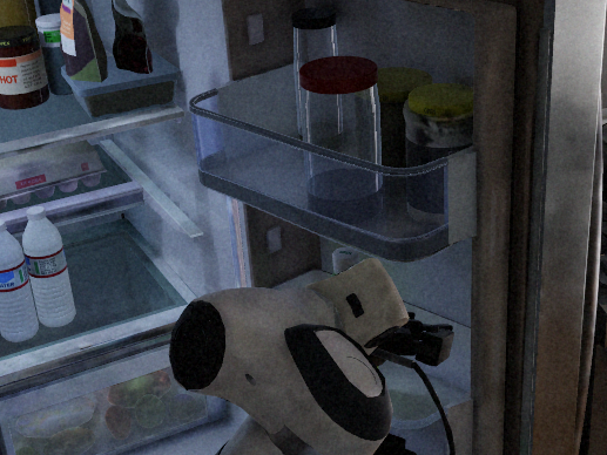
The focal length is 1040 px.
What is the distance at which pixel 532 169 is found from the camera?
1.007m

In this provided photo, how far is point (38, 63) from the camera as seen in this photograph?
1562mm

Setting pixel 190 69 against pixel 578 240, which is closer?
pixel 578 240

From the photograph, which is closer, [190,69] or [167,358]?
[190,69]

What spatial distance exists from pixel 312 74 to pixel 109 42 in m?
0.901

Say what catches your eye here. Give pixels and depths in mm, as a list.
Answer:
- water bottle (9, 309): 1632 mm

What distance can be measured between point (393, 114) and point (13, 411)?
2.780 feet

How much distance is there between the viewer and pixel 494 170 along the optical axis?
0.995 meters

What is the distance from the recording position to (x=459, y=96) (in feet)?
3.336

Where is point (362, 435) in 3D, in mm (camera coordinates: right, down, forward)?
(43, 154, 762)

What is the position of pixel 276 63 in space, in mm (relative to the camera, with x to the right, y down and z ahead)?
(-32, -197, 1256)

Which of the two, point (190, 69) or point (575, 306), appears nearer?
point (575, 306)

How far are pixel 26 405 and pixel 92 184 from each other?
0.398 meters

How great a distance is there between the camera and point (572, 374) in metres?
1.177

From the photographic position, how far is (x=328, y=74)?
1.016 meters

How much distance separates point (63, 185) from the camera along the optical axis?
1.756m

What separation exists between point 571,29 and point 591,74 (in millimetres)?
67

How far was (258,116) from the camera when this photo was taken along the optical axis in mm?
1254
